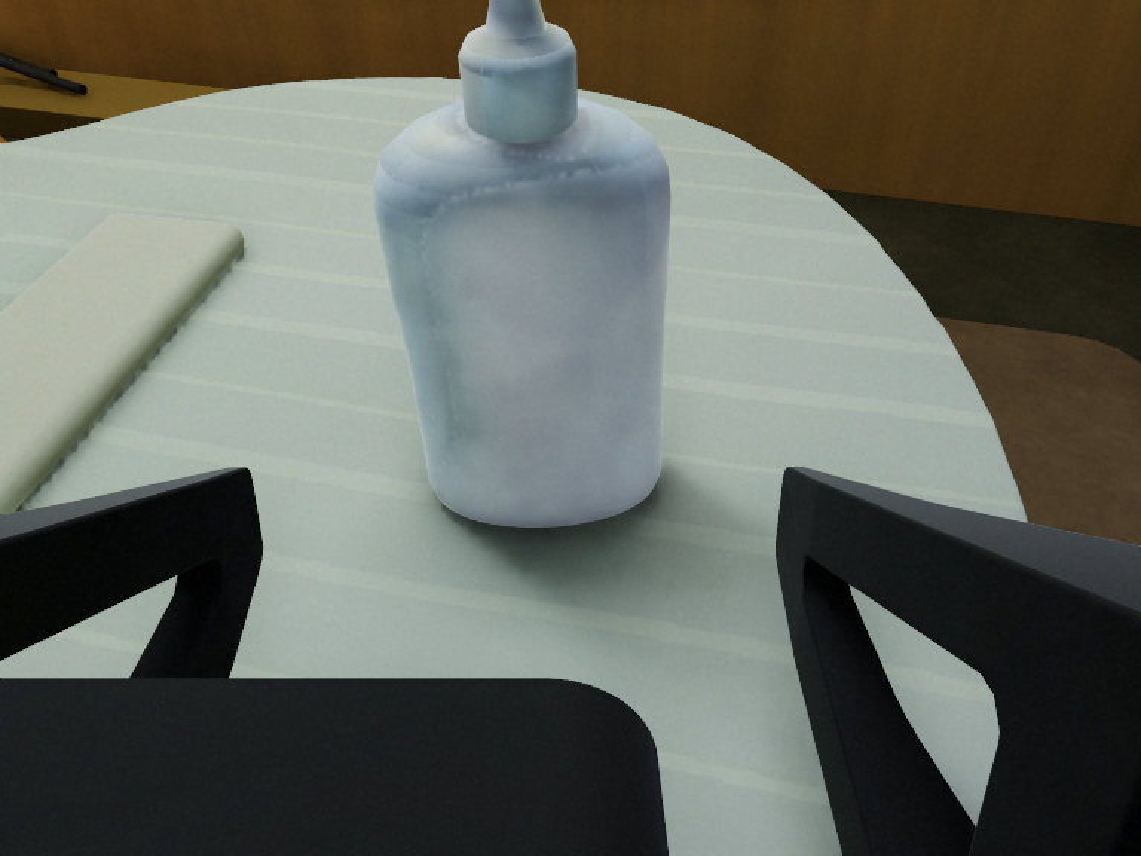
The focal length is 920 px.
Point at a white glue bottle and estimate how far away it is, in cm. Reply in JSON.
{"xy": [571, 256], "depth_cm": 13.5}
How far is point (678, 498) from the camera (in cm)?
18.1
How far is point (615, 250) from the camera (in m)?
0.137
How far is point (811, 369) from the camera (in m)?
0.209
